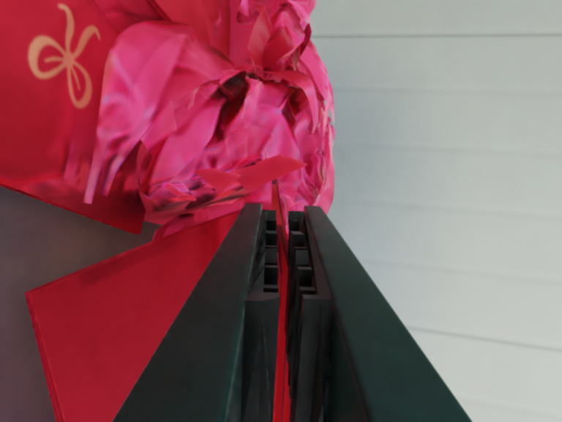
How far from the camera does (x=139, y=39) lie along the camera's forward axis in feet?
0.397

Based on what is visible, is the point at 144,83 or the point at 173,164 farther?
the point at 173,164

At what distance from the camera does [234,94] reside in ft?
0.549

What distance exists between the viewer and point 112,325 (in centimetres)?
12.2

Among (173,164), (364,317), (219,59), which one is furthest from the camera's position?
(219,59)

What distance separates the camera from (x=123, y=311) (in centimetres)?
12.7

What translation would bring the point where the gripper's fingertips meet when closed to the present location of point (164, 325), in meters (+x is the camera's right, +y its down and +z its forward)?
(-0.052, 0.040, 0.064)

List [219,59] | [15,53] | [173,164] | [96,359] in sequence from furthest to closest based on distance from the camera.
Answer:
[219,59]
[173,164]
[96,359]
[15,53]

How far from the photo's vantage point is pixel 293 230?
6.9cm

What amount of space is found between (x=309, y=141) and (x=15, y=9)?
0.479ft

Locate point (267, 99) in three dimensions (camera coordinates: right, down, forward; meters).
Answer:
(-0.008, -0.064, 0.191)

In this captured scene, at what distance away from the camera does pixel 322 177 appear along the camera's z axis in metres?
0.213

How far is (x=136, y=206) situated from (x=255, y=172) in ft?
0.214

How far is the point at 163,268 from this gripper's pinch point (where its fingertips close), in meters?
0.084

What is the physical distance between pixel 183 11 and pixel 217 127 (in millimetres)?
61

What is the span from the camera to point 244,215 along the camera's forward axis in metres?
0.070

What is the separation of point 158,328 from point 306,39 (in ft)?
0.643

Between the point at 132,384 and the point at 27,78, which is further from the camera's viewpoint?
the point at 132,384

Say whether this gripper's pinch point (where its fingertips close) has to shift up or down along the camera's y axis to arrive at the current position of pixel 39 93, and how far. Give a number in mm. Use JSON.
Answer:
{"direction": "up", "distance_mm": 47}

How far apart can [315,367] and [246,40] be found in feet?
0.758

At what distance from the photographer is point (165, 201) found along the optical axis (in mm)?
141

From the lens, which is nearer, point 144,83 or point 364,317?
point 364,317

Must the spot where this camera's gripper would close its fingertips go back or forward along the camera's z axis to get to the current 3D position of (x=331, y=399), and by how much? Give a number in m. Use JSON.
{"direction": "back", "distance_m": 0.046}

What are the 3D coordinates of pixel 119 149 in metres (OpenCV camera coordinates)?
(-0.056, -0.021, 0.115)

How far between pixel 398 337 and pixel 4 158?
0.364 ft

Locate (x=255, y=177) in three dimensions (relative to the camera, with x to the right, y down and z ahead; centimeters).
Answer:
(-1.0, -1.3, 13.0)

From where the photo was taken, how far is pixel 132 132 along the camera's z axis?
0.117 m
